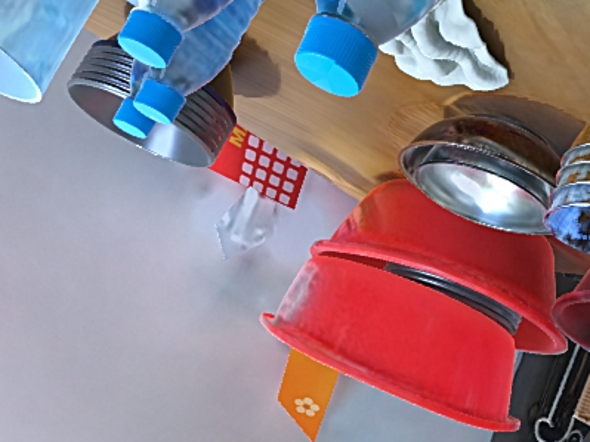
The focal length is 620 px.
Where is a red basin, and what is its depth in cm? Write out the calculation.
Location: (460, 343)
Opposite edges: (288, 288), (511, 384)
Span in pixels = sqrt((511 - 288)^2 + (384 - 288)^2) = 243 px
True span: about 32.0 cm
Distance from the camera = focal length * true span / span in pixels = 620 * 32.0 / 243 = 81.6 cm
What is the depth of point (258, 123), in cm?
86.4
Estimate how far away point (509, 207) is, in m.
0.663
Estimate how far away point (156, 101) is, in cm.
36.9
